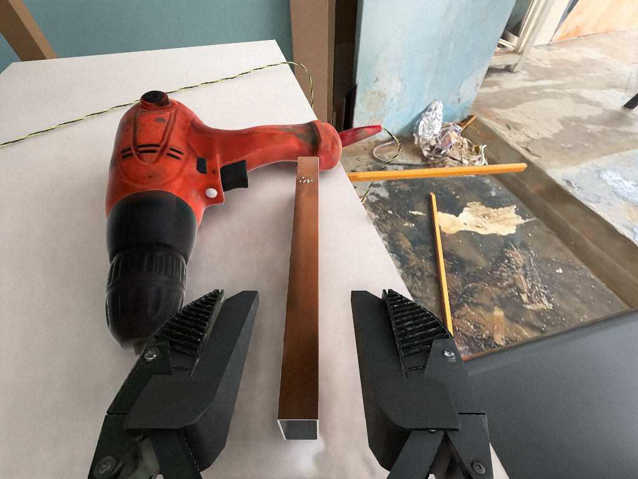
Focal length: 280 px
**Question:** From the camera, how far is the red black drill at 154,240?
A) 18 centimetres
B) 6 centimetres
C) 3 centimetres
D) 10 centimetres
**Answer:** A

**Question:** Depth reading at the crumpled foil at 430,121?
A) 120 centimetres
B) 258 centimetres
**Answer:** A

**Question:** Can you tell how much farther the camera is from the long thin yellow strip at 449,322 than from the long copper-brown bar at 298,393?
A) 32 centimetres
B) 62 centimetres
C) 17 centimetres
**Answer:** B

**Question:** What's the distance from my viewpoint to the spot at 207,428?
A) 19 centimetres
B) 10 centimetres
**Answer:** B

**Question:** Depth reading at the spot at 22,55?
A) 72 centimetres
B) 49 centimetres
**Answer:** A

